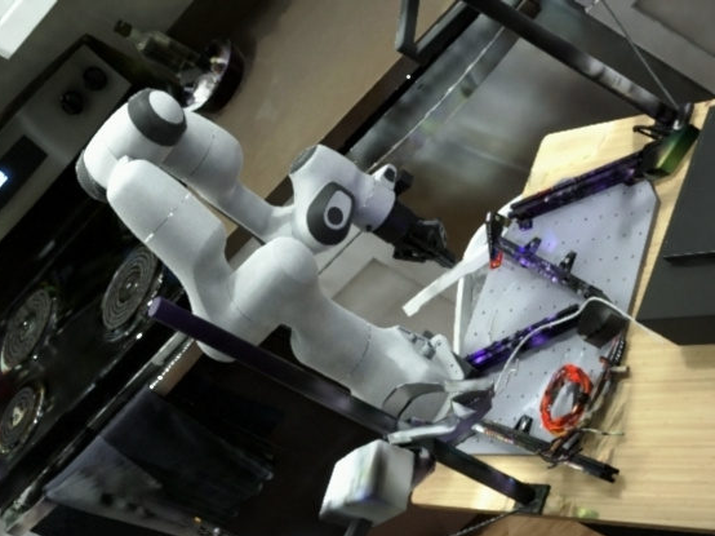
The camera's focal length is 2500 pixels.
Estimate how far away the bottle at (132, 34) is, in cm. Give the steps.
Actual span ≈ 20.5 cm
Edge pixels: (97, 14), (183, 63)
Span in the image = sqrt((183 - 97)^2 + (63 - 14)^2) = 99 px
Distance = focal length * actual span / span in the image = 2500 * 20.5 / 99 = 517.7 cm
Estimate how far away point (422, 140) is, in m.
4.574
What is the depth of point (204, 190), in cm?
419.4
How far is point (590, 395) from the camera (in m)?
3.772
